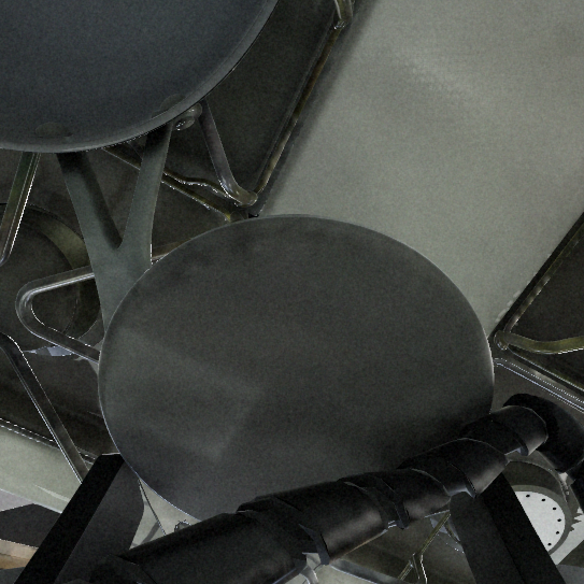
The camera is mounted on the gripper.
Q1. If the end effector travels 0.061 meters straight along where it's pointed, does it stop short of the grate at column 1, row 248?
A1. Yep

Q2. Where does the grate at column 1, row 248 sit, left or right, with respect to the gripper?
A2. Left

